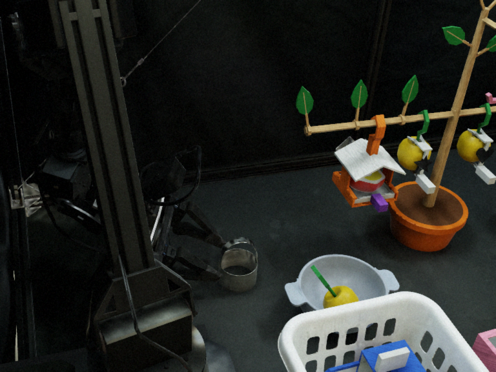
The metal cutter at (232, 255) is at a depth of 0.900 m.
The real-world distance between the metal cutter at (232, 255) and the small house-shaped box at (354, 154) is approximately 0.230 m.
From the viewpoint of this photo, the tree at (443, 216) is 0.950 m away.
